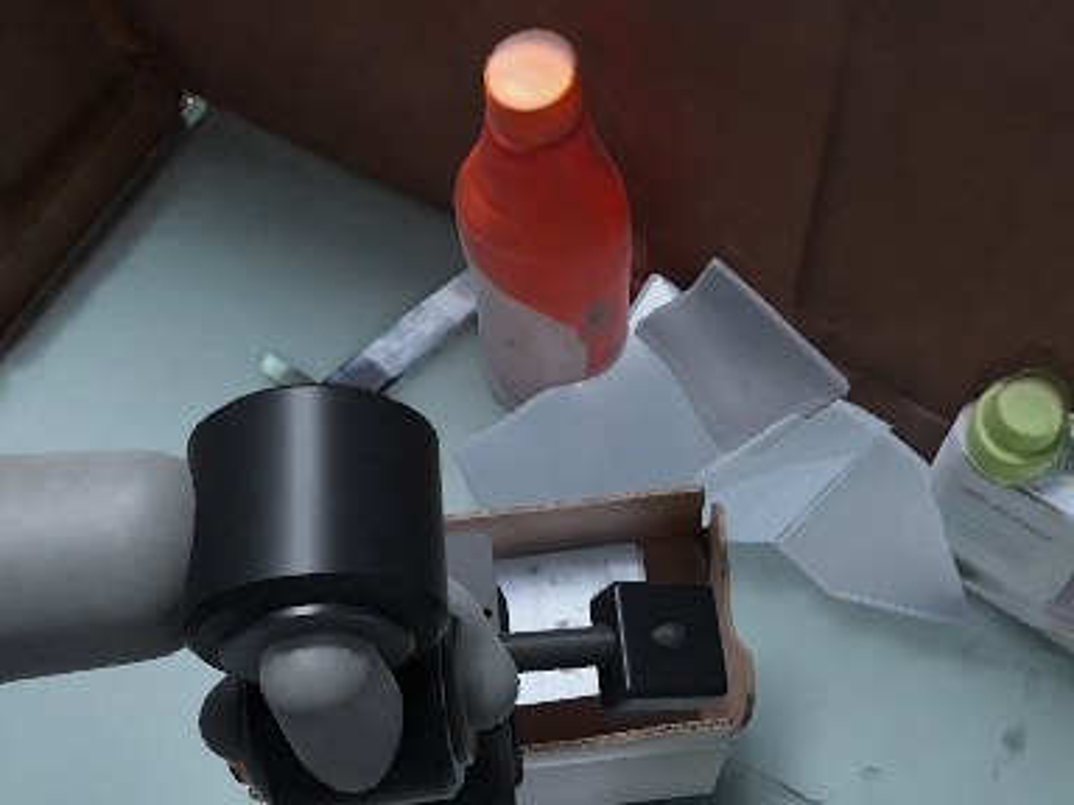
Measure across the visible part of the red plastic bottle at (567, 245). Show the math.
True size ≈ 8.7 cm
Opposite edges: (468, 265), (629, 233)
Apparent size = sqrt((629 - 468)^2 + (265 - 233)^2) = 164 px
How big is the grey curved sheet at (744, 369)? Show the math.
True size ≈ 9.2 cm
Opposite edges: (681, 293), (785, 417)
Apparent size = sqrt((785 - 681)^2 + (417 - 293)^2) = 162 px
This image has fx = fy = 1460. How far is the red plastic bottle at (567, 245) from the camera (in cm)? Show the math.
Depth = focal length * true size / apparent size = 1460 * 8.7 / 164 = 77.5 cm
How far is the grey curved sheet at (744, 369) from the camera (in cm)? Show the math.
Depth = focal length * true size / apparent size = 1460 * 9.2 / 162 = 82.9 cm
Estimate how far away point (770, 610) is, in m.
0.847
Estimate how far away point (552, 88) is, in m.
0.631
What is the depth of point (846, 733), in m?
0.820
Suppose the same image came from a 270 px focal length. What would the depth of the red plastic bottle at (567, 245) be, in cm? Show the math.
Depth = focal length * true size / apparent size = 270 * 8.7 / 164 = 14.3 cm
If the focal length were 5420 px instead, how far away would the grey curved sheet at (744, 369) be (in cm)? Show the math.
Depth = focal length * true size / apparent size = 5420 * 9.2 / 162 = 307.8 cm
